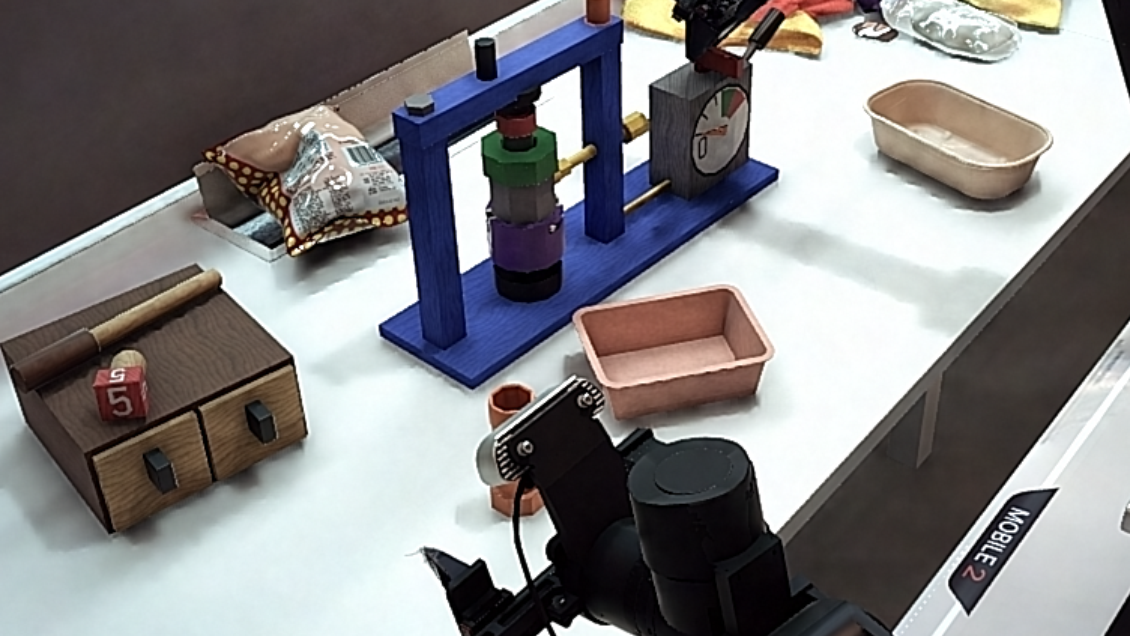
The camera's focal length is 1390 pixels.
**Teleop here, how wide is the tray @ <669, 364> so I can set the jaws (m)?**
Roughly 0.14 m.

